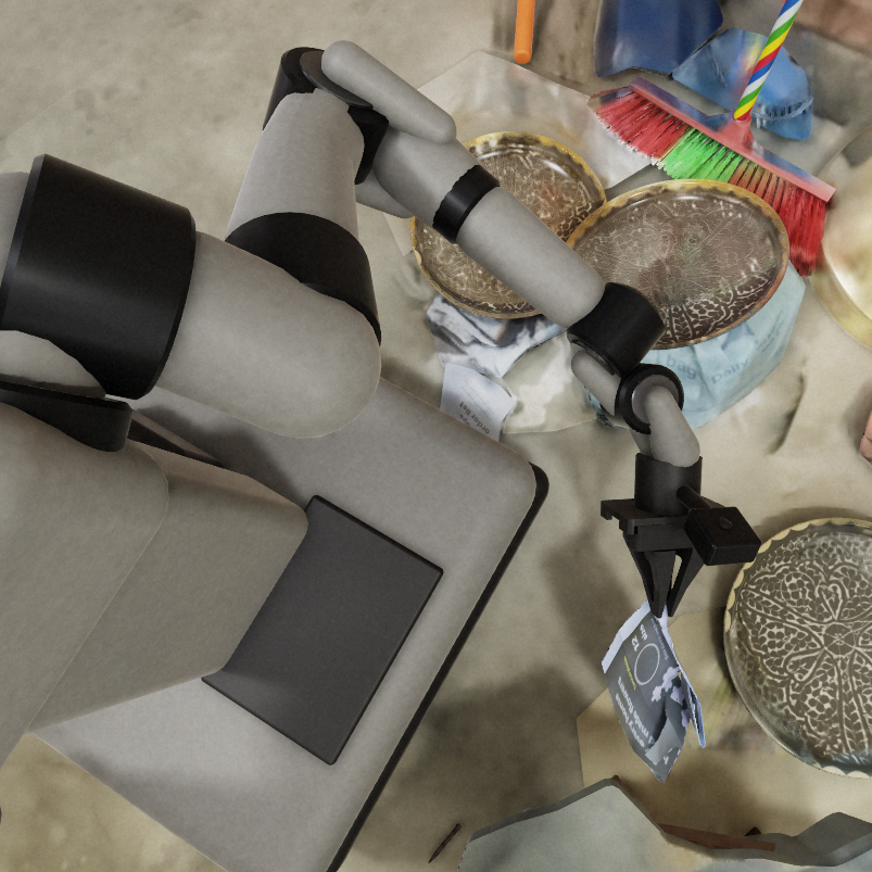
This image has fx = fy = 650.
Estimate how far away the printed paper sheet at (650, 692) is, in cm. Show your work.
Actual span ≈ 7.5 cm
Edge pixels: (612, 705), (689, 679)
Apparent span = √((689 - 612)² + (705 - 679)²) = 81 px
Depth = focal length · actual span / apparent span = 650 · 7.5 / 81 = 60.2 cm
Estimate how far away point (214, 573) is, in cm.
46.8
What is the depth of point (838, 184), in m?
0.835
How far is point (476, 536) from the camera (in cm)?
62.6
